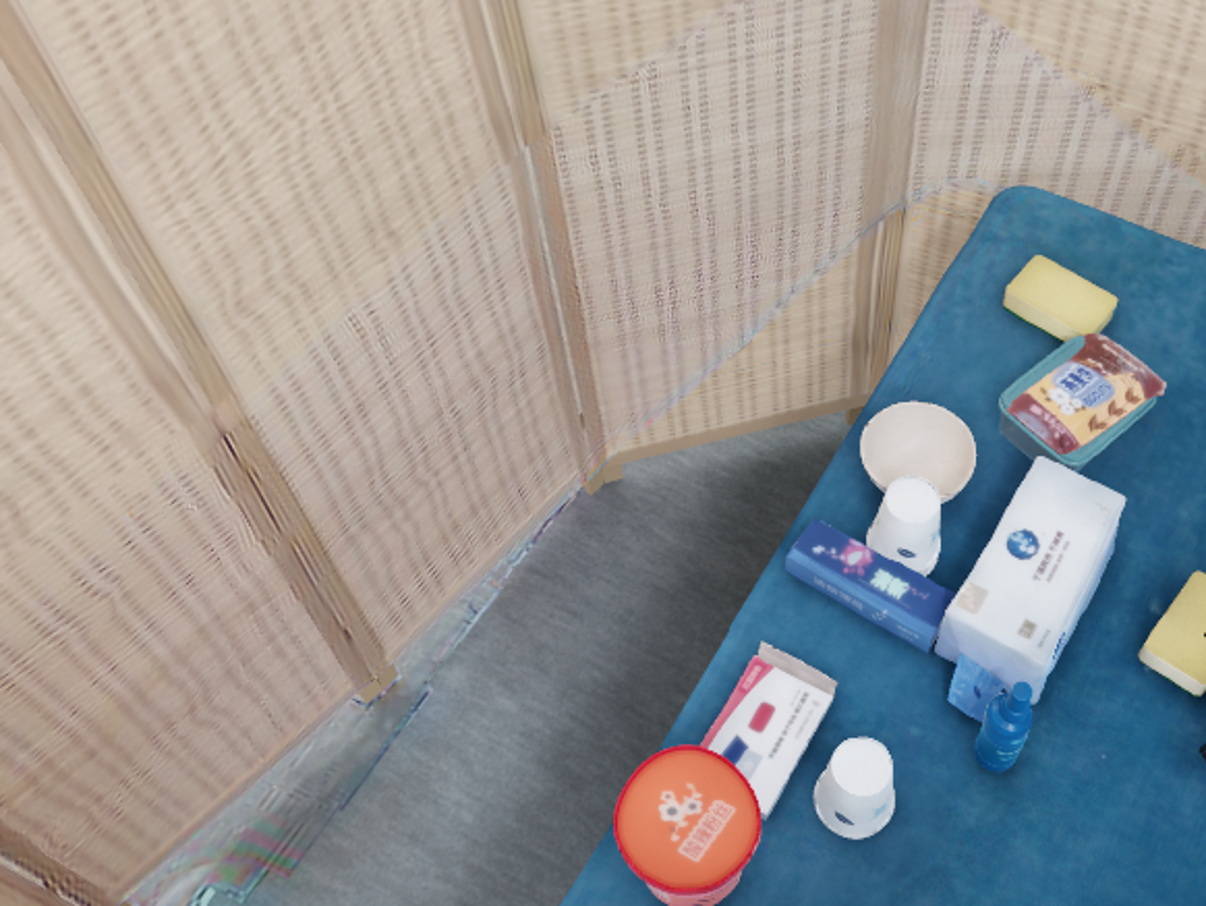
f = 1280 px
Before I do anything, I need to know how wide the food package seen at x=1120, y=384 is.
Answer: Approximately 0.08m.
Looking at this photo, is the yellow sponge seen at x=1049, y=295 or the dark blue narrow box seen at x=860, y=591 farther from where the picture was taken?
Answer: the yellow sponge
